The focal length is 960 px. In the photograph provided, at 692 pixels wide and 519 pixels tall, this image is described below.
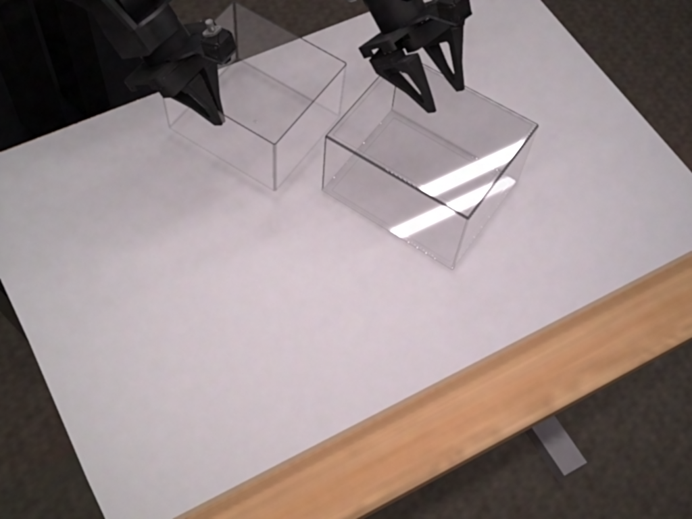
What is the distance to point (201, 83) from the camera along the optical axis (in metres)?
1.021

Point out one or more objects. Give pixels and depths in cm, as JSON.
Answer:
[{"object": "clear plastic case", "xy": [482, 158], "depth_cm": 104.2}]

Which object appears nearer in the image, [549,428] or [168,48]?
[168,48]

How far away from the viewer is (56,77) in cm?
175.1

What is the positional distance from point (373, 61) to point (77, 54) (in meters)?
0.767

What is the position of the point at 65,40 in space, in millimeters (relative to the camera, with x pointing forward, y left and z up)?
(1591, 468, 364)

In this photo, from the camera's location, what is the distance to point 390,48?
1.002 m

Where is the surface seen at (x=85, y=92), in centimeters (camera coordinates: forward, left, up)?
(171.3, 46.7, 29.9)

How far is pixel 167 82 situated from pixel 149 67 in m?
0.041

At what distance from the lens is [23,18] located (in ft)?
4.870

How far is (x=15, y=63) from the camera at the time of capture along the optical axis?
1.542 meters

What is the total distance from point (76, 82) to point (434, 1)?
2.803 ft

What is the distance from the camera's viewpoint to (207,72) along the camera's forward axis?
102.4cm

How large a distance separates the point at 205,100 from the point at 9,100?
0.894 metres

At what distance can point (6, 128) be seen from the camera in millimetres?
1751

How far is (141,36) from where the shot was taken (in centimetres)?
97.0

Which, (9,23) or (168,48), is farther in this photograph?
(9,23)

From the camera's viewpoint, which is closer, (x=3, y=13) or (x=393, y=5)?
(x=393, y=5)
